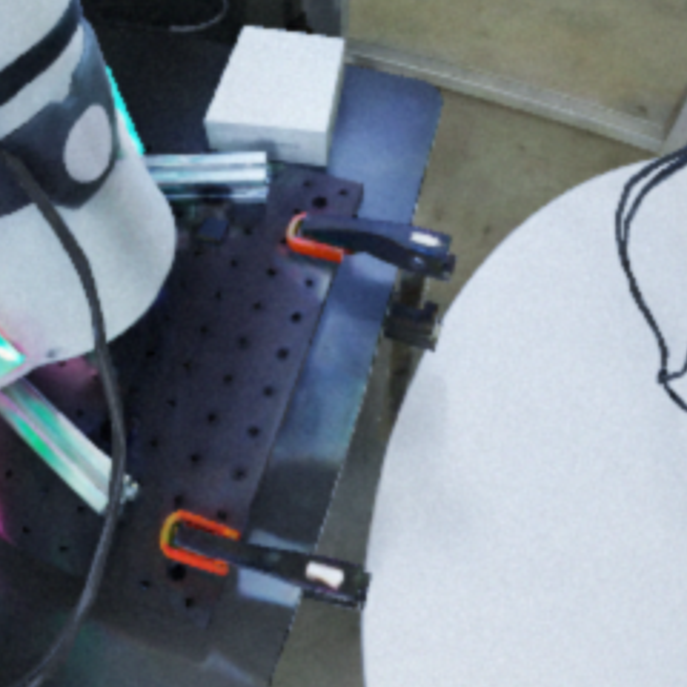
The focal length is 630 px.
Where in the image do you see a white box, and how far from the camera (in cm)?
(264, 78), 43.9 cm

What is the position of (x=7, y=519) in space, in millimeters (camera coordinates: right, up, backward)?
(-189, -107, -320)

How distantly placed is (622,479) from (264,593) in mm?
301

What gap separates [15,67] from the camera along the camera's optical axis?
0.601 ft

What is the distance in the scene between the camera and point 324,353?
0.387 metres

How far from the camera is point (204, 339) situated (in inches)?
14.80

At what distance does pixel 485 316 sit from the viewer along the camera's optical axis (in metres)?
0.532

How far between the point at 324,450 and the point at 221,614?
0.109 metres

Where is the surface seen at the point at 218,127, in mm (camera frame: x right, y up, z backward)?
(-89, 153, -427)

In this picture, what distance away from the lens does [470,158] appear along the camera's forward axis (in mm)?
1589

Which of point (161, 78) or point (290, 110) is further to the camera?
point (161, 78)

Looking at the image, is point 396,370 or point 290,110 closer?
point 290,110

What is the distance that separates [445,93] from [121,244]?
1.608 metres

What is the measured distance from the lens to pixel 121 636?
0.308 meters

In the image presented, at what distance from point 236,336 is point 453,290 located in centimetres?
108.0

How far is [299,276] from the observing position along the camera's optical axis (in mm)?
397

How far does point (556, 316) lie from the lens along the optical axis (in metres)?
0.534

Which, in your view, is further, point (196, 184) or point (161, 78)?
point (161, 78)
